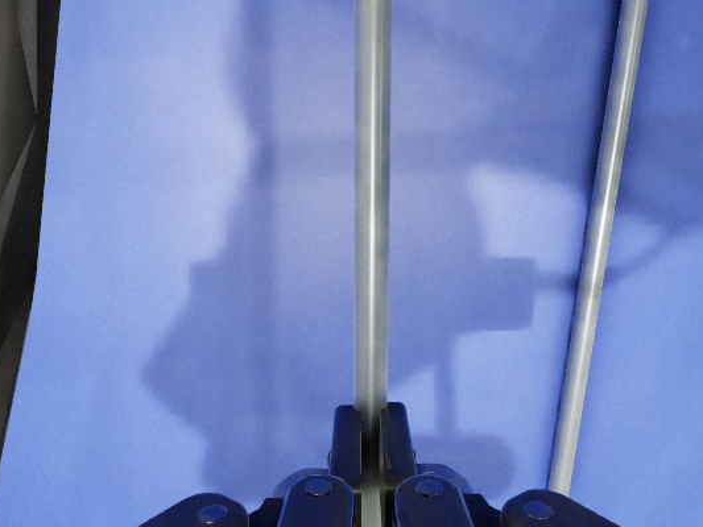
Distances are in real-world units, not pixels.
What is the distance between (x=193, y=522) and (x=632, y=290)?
0.199 meters

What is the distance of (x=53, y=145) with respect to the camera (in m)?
0.223

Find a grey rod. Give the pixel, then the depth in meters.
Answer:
(621, 77), 0.209 meters

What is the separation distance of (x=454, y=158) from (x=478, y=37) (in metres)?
0.044

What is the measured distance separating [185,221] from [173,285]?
27 millimetres

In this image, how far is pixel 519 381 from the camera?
0.247 m

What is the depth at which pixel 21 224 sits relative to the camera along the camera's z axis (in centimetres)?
4.1

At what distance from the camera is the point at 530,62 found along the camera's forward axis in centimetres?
21.6

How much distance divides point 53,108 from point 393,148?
128 millimetres

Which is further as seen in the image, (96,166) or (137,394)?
(137,394)

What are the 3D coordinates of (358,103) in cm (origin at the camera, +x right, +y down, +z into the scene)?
(0.1, -3.5, 12.9)

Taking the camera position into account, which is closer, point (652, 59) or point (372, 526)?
point (372, 526)

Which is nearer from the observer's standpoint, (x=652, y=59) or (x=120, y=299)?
(x=652, y=59)

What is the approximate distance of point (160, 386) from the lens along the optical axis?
248 mm

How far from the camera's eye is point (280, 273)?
0.235 m

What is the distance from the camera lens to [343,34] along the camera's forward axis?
0.213 m

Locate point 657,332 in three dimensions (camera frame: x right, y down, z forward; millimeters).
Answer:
(127, 29, 241)

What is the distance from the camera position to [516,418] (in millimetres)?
251
